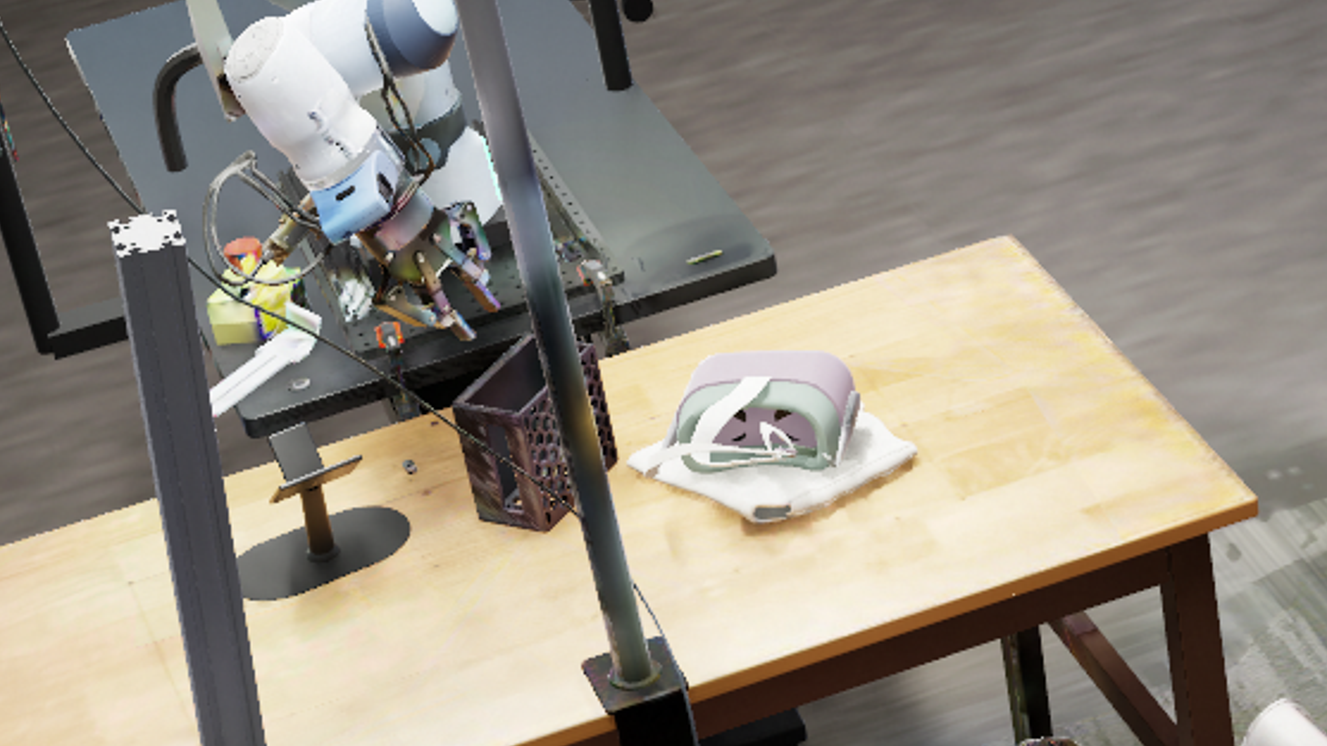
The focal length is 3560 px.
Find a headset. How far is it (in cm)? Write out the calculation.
Position in the image: (773, 387)
Opposite edges: (674, 415), (859, 408)
Size in pixels = sqrt((859 - 674)^2 + (415 - 408)^2) = 185 px
True size ≈ 17.6 cm
Depth = focal length * true size / size in pixels = 3560 * 17.6 / 185 = 338.7 cm
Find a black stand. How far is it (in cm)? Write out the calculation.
Position in the image: (306, 558)
Opposite edges: (276, 434), (335, 581)
Size in pixels = sqrt((335 - 276)^2 + (581 - 434)^2) = 158 px
True size ≈ 15.1 cm
Depth = focal length * true size / size in pixels = 3560 * 15.1 / 158 = 340.2 cm
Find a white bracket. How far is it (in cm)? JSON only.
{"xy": [291, 346], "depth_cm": 381.4}
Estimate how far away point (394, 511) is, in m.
3.455
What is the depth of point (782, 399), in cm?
333.9
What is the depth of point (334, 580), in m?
3.367
